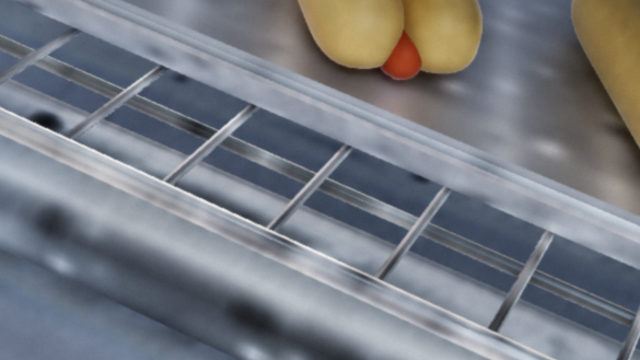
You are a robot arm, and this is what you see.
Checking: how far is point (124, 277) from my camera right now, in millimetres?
Roughly 266 millimetres
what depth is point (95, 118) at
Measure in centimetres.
Roughly 22 centimetres
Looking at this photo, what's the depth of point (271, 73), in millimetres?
Roughly 214 millimetres
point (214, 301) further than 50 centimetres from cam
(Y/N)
N
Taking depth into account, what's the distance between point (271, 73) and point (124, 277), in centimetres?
Roughly 7 centimetres
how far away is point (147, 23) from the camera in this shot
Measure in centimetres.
Roughly 22 centimetres
